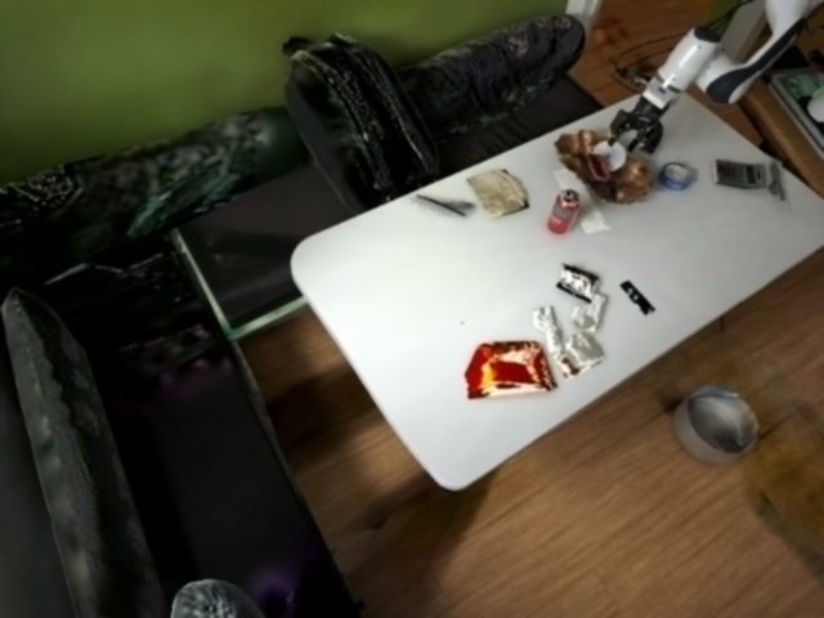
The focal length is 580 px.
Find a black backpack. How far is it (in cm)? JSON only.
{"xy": [377, 134], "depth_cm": 172.5}
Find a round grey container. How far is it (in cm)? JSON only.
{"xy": [719, 435], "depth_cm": 214.0}
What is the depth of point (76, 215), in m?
1.560
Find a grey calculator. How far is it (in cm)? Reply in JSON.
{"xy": [755, 175], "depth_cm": 179.1}
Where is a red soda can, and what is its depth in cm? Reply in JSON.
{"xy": [569, 202], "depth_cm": 154.4}
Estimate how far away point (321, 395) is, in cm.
211.4
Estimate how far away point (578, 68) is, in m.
3.244
